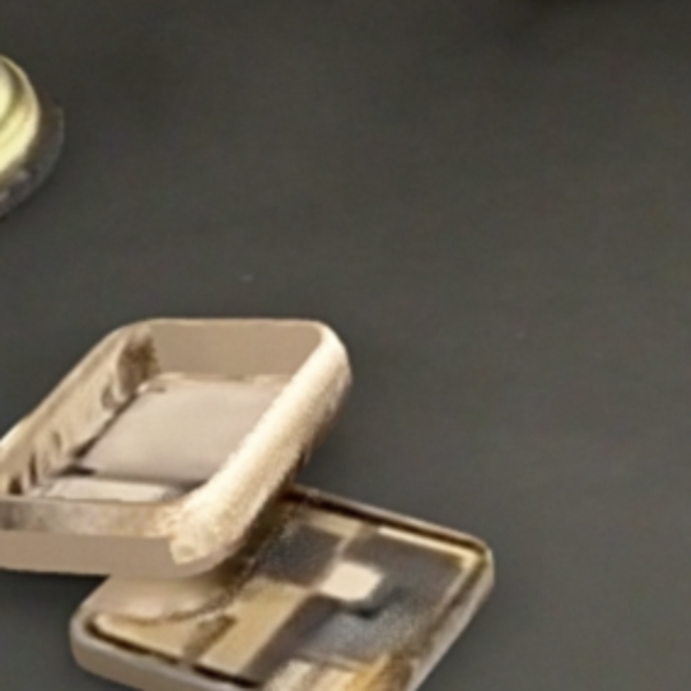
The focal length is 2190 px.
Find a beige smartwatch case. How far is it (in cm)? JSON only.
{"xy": [105, 475], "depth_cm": 24.5}
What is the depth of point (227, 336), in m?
0.261
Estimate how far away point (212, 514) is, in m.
0.226
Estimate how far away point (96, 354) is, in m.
0.259
